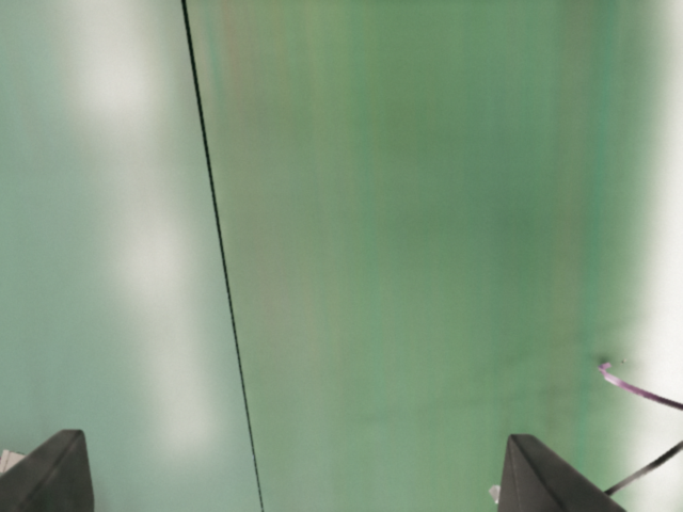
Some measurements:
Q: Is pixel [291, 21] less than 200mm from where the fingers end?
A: Yes
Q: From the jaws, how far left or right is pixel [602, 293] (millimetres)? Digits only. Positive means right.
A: 57
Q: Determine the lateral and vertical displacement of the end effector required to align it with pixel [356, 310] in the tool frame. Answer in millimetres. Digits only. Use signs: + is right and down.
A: 11, 14
